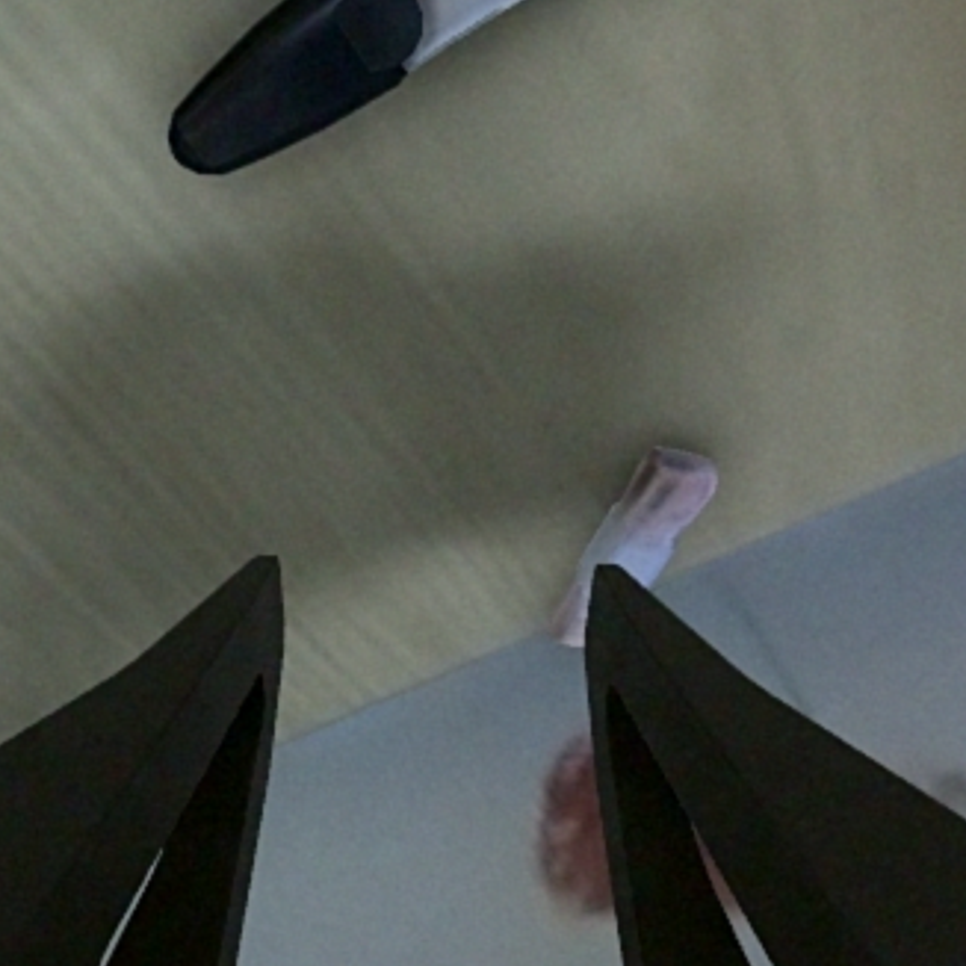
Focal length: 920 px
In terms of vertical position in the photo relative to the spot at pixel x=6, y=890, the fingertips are further up.
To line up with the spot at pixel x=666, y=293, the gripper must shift right.
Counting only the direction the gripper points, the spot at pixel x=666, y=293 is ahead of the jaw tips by 3.1 inches.
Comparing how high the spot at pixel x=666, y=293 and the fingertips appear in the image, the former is higher.
